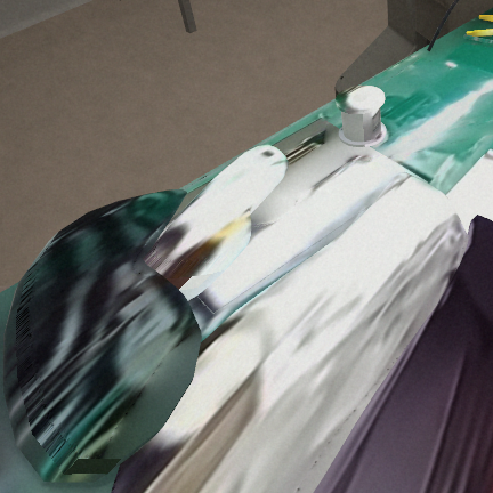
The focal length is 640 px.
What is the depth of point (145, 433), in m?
0.636
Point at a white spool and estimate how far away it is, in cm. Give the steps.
Pixel: (366, 126)
Edges: (359, 85), (362, 147)
Apparent size = sqrt((362 - 359)^2 + (147 - 85)^2) = 62 px
Real size ≈ 9.5 cm
Distance = focal length * real size / apparent size = 640 * 9.5 / 62 = 98.1 cm
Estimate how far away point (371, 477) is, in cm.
58.6
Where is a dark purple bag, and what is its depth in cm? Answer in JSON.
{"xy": [401, 479], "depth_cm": 58.1}
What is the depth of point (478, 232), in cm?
79.8
